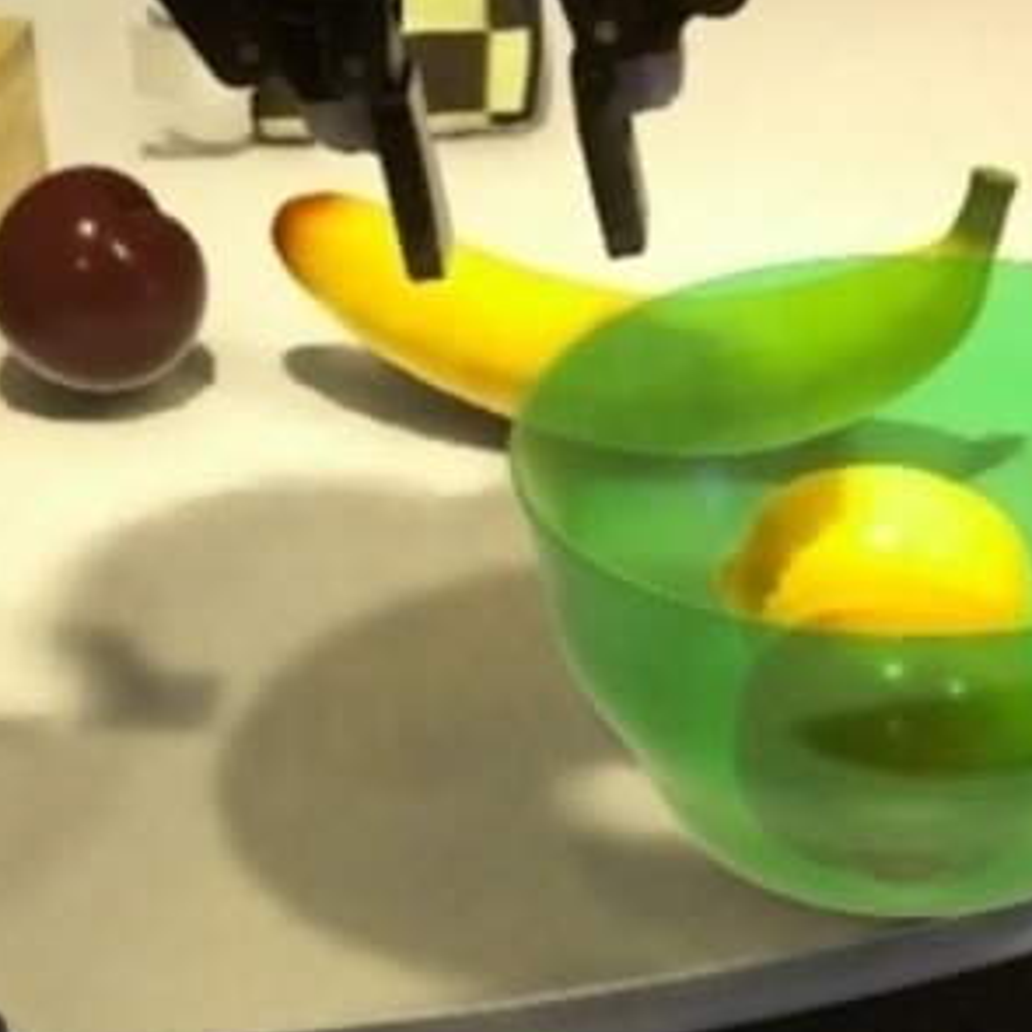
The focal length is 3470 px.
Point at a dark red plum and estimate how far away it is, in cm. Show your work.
Position in the image: (57, 264)
Edge pixels: (12, 203), (174, 365)
Apparent size = sqrt((174 - 12)**2 + (365 - 203)**2) = 229 px
Actual size ~ 5.5 cm
Distance = focal length * actual size / apparent size = 3470 * 5.5 / 229 = 83.3 cm
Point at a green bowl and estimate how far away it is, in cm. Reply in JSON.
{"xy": [785, 753], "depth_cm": 60.8}
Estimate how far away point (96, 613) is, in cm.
76.7
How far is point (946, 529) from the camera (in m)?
0.677
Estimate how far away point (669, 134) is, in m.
0.976
